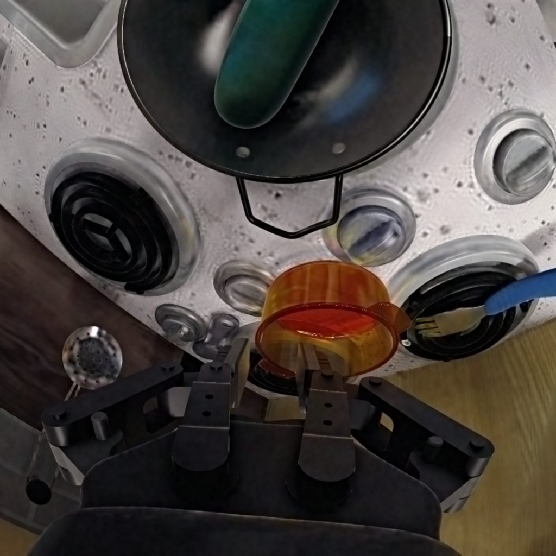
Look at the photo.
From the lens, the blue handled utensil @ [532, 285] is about 0.127 meters away.
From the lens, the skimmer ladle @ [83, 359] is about 0.173 meters away.
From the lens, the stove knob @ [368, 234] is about 0.146 meters away.
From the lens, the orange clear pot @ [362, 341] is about 0.200 meters away.
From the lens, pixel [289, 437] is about 0.070 meters away.
